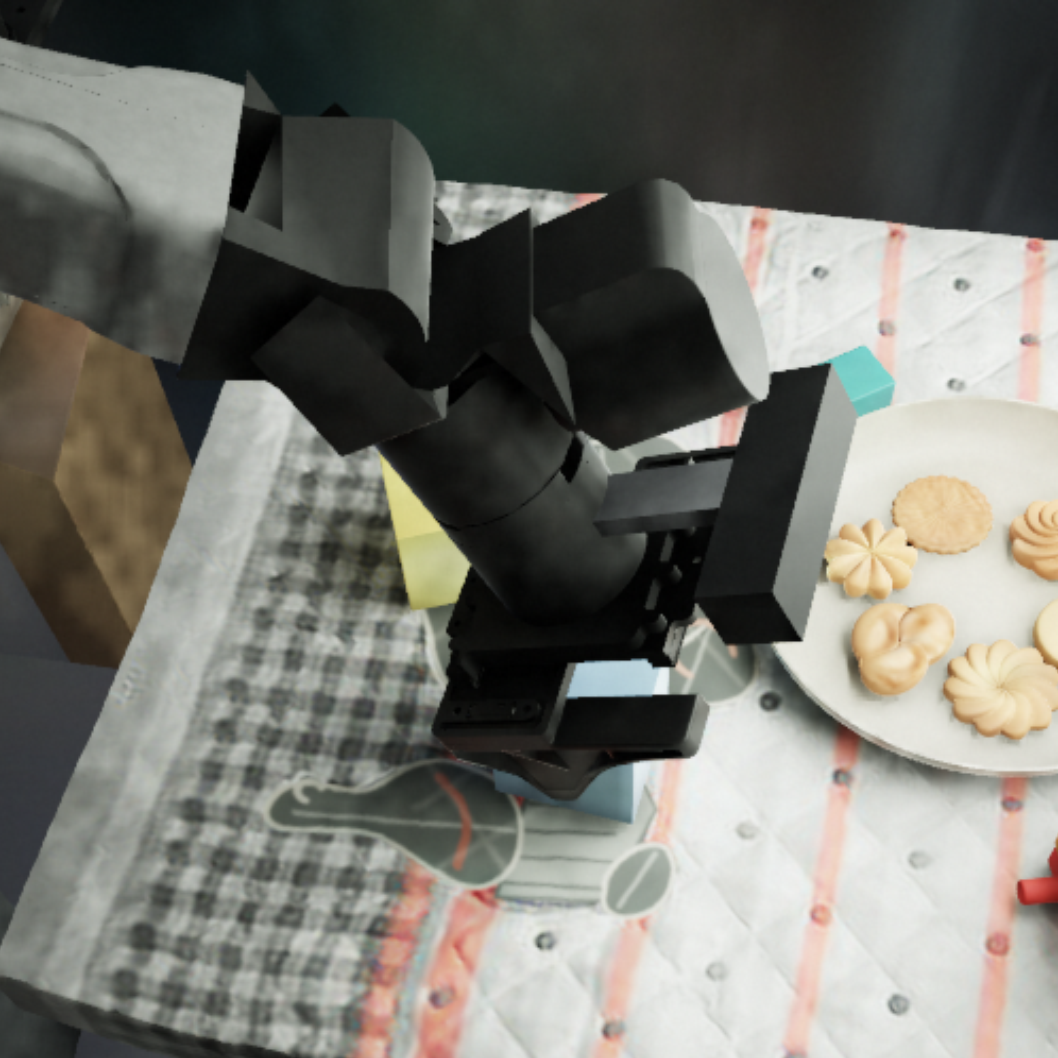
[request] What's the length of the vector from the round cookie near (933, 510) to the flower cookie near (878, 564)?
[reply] approximately 4.6 cm
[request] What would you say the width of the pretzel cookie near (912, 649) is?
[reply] approximately 3.9 cm
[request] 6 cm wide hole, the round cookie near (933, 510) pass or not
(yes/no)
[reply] yes
